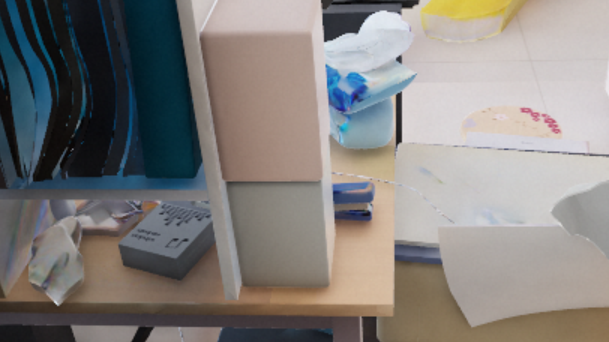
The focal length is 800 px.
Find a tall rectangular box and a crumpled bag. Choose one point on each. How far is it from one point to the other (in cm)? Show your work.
Tall rectangular box: pixel (264, 194), depth ≈ 76.3 cm
Crumpled bag: pixel (65, 278), depth ≈ 83.6 cm
Difference across the image ≈ 23.2 cm
Depth difference = 83.6 − 76.3 = 7.3 cm
Straight-line distance = √(difference across the image² + depth difference²) = √(23.2² + 7.3²) = 24.3 cm
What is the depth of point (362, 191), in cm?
88.3
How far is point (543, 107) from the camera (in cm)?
266.0
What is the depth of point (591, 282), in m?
0.927
